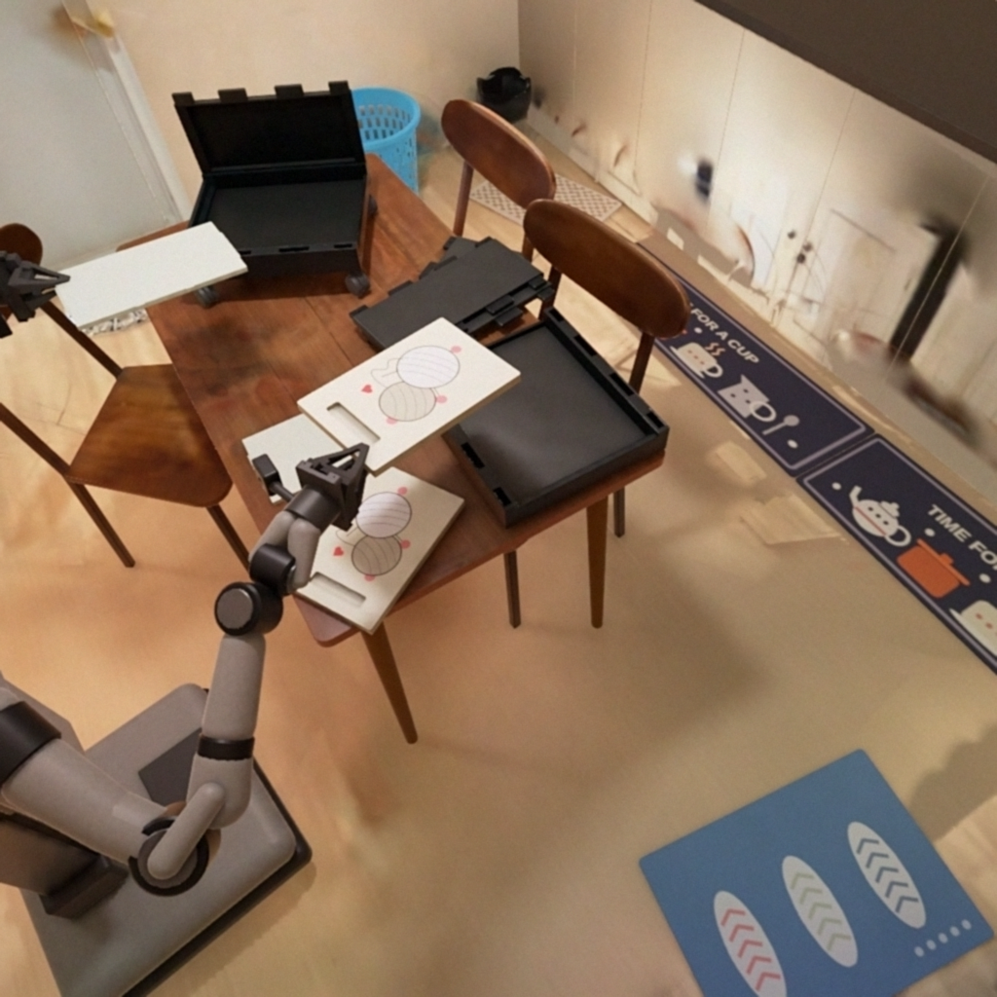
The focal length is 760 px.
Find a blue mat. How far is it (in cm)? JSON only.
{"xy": [784, 904], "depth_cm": 156.6}
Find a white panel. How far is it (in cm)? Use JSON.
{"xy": [151, 276], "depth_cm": 128.6}
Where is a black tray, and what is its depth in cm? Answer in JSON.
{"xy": [546, 442], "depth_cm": 132.8}
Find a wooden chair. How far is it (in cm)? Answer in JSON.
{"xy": [122, 441], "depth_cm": 180.8}
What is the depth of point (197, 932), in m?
1.459
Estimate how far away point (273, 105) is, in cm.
160.1
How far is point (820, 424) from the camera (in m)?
2.290
